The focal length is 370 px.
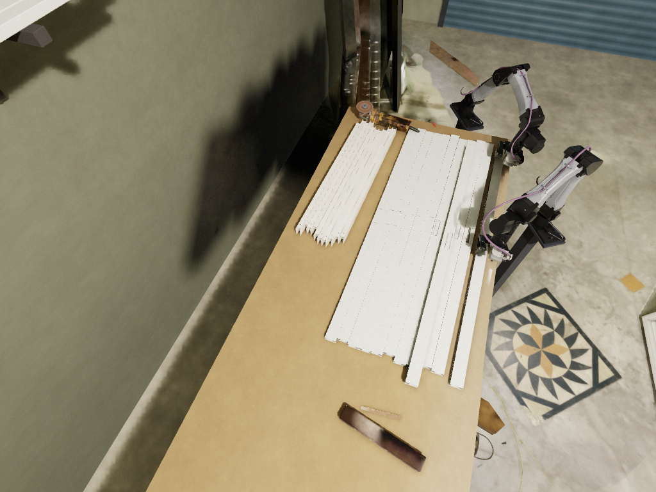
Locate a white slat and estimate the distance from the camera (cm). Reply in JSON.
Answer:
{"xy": [466, 327], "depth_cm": 131.9}

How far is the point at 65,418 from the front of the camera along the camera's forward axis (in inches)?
60.94

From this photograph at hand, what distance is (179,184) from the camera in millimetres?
1821

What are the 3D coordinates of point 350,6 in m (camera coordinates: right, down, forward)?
(0.142, -1.497, 2.307)

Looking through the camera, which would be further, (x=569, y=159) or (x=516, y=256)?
(x=516, y=256)

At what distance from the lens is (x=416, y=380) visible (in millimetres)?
1203

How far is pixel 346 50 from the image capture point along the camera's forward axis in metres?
2.547

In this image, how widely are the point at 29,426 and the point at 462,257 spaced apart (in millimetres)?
1786

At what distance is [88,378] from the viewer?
1612mm

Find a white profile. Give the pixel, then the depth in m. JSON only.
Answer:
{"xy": [331, 215], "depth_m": 1.583}

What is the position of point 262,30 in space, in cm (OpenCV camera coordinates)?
(-37.7, -125.0, 213.7)

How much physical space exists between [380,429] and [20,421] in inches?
51.34

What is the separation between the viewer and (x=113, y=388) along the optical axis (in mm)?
1792

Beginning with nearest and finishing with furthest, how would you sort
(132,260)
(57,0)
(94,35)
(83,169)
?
(57,0), (94,35), (83,169), (132,260)

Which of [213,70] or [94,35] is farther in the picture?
[213,70]

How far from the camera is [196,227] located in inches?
81.43

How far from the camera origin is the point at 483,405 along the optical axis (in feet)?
4.000

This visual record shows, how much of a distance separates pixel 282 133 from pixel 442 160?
1.429 meters

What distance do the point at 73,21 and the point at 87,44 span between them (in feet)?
0.235
